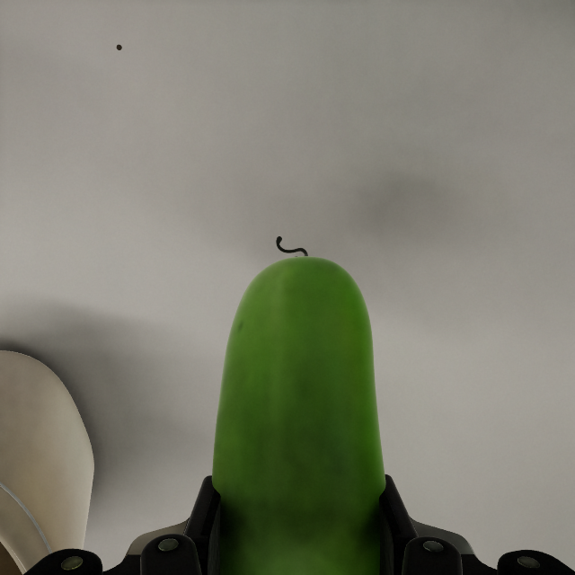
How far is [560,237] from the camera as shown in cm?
37.0

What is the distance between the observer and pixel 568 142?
0.353 meters

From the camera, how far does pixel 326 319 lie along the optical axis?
161mm

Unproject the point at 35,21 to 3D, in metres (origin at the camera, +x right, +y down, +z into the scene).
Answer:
(-0.131, -0.138, 0.278)

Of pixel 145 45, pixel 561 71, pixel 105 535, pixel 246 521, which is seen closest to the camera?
pixel 246 521

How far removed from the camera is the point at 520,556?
0.113 meters

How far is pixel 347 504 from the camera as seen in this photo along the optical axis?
5.42 inches

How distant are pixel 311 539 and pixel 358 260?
230 mm

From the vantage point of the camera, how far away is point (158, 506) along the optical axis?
0.366 metres

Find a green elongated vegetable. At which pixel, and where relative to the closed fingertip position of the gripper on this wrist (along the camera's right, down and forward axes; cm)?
(314, 322), offset (0.5, -5.6, -0.4)

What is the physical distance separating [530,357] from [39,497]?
329 mm

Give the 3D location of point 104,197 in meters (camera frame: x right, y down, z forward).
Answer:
(-0.105, -0.052, 0.307)

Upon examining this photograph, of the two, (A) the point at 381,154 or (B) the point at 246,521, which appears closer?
(B) the point at 246,521

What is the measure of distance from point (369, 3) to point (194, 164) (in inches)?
5.37

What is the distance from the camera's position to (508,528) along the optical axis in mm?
431

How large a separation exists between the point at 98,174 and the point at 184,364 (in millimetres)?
126

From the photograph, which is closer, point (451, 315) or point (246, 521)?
point (246, 521)

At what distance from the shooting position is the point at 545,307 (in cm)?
38.3
